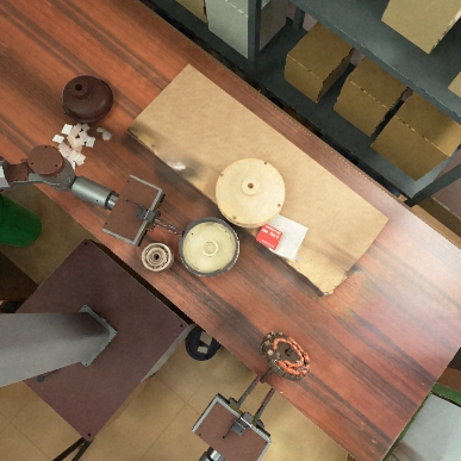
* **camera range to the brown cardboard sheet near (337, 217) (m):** 0.835
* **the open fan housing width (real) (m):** 0.150
